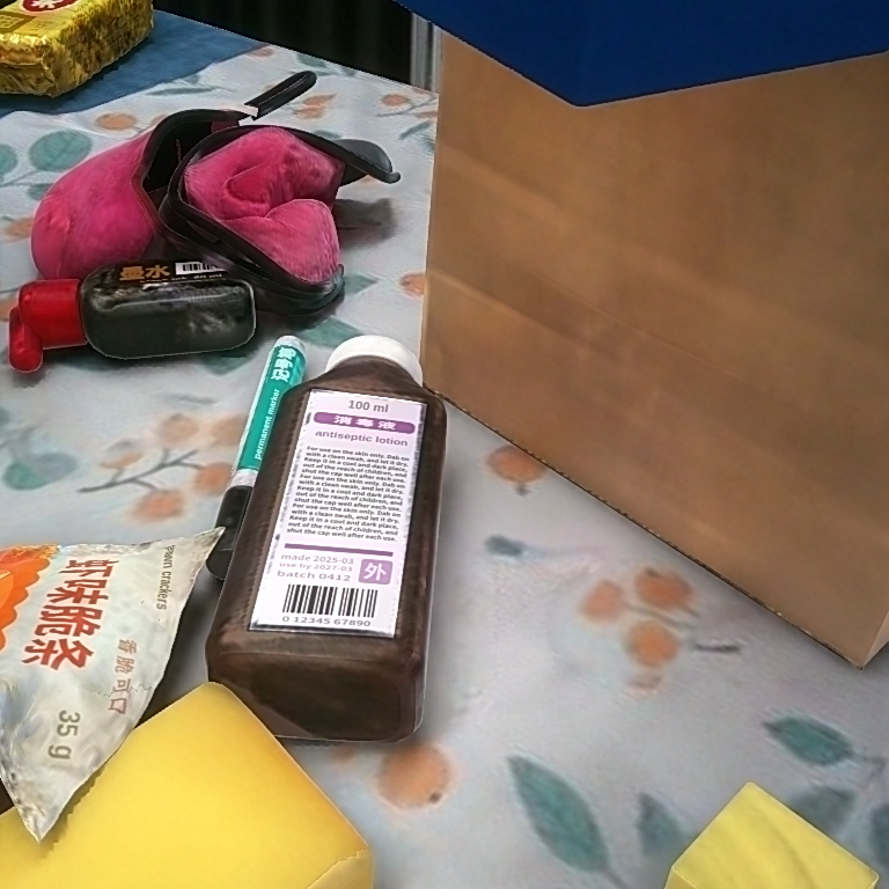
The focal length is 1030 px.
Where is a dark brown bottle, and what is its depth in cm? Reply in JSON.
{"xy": [362, 475], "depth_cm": 33.0}
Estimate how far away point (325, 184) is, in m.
0.508
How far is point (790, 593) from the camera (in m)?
0.335
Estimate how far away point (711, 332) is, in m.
0.318
